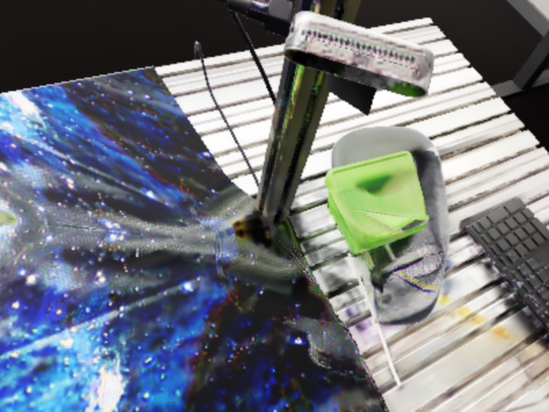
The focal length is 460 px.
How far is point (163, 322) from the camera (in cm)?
49.9
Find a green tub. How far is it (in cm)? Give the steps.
Position in the image: (382, 184)
Edges: (331, 216), (421, 191)
Span in the image = √((421 - 331)² + (216 - 191)²) = 93 px
True span ≈ 11.7 cm
Distance = focal length · true span / span in the image = 460 · 11.7 / 93 = 57.9 cm
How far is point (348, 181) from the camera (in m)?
0.56
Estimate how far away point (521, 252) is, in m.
0.64
